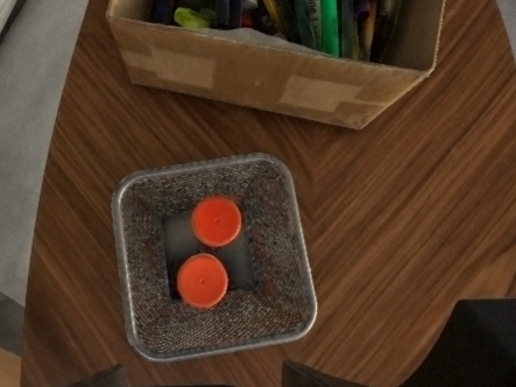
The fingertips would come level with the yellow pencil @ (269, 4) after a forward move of 23.5 cm.
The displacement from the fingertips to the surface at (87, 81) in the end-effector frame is 9.5 cm to the left, 4.6 cm up and 25.1 cm forward.
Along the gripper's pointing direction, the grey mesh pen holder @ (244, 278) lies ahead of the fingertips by 15.3 cm.
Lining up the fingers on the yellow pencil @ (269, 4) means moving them 5.2 cm to the right and 10.8 cm up.
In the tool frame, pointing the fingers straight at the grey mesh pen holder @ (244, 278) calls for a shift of 3.2 cm to the right and 8.4 cm down.
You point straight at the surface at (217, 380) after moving 1.1 cm to the right and 14.5 cm down.
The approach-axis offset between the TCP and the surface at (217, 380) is 11.2 cm.
